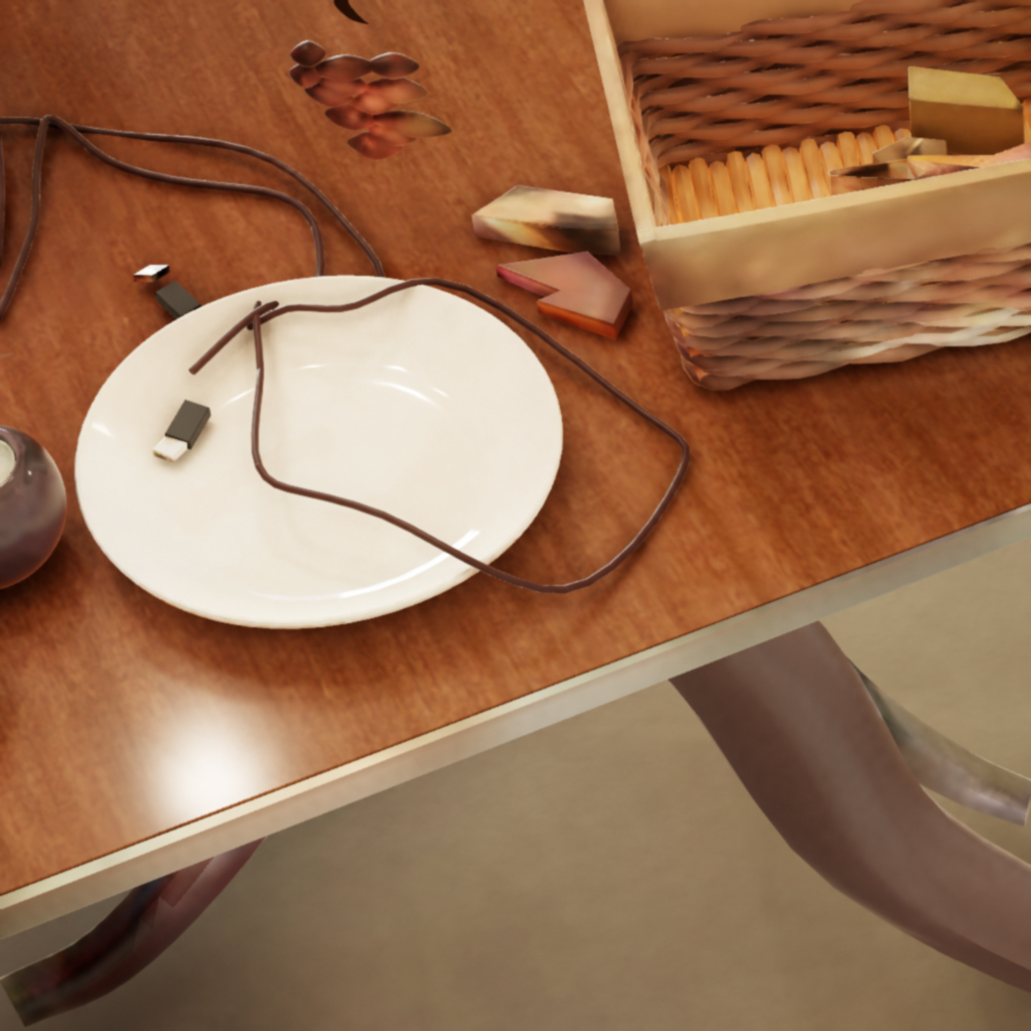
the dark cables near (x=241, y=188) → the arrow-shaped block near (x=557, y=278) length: 0.6 feet
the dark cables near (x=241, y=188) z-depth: 6.5 feet
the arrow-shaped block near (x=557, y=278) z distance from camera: 6.3 feet
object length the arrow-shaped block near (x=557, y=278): 0.2 feet
